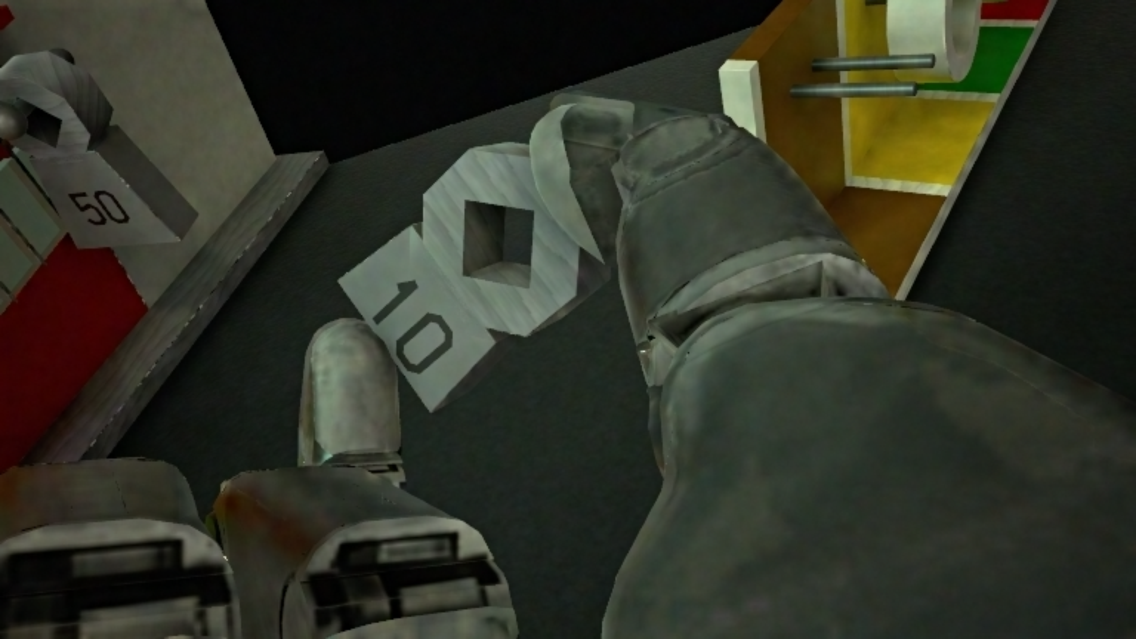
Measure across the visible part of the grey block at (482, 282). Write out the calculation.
Actual size ≈ 2.4 cm
Edges: (423, 207), (525, 337)
Size in pixels = √((525 - 423)² + (337 - 207)²) = 165 px
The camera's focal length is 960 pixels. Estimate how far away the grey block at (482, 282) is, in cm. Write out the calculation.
Depth = focal length × actual size / size in pixels = 960 × 2.4 / 165 = 14.0 cm
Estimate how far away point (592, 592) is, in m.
0.21
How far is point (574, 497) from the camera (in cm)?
23.2
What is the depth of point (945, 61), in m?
0.27
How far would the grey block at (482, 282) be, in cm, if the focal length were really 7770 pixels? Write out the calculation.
Depth = focal length × actual size / size in pixels = 7770 × 2.4 / 165 = 113.0 cm
